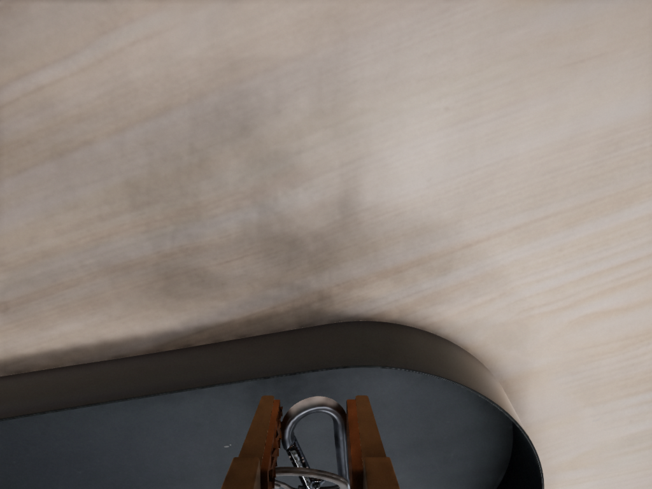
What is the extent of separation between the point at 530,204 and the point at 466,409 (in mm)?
98

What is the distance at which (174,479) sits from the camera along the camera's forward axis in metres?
0.224

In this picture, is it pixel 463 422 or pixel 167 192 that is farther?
pixel 463 422

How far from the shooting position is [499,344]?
19.6 cm

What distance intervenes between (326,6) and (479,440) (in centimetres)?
19.5

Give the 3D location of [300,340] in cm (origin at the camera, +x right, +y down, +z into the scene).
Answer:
(-1.0, 3.8, 18.0)

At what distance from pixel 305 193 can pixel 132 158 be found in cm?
6.1

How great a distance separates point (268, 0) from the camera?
14.0 centimetres

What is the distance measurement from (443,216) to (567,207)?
0.046 m

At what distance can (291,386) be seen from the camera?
0.201 m

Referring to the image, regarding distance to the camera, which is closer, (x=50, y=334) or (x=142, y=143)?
(x=142, y=143)

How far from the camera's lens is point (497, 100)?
0.154 metres

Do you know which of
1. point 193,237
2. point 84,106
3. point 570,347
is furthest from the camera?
point 570,347

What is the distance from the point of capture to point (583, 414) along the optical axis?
0.214 metres

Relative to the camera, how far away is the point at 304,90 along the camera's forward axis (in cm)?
15.1

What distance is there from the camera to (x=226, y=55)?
0.480 feet

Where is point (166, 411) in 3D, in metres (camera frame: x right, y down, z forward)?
(-0.071, 0.075, 0.206)
